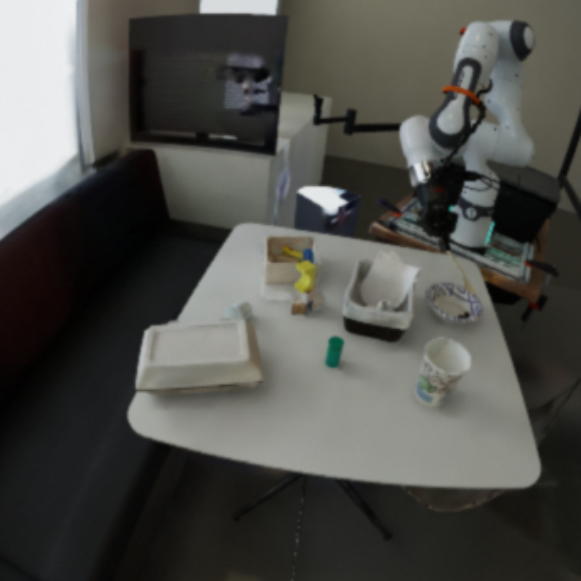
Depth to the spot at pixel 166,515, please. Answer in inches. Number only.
43.8

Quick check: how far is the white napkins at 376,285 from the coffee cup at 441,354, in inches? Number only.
10.1

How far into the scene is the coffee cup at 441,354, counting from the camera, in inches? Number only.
26.6

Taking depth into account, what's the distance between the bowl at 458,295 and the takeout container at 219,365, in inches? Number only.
25.0

